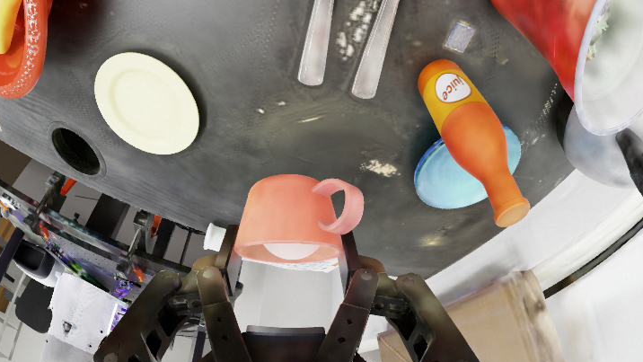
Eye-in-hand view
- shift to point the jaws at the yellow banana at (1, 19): 22.1 centimeters left; 15.7 centimeters up
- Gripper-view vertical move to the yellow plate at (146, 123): Up
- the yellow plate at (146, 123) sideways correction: 12.0 centimeters left
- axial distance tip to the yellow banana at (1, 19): 0.6 centimeters
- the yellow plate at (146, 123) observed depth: 21.5 centimeters
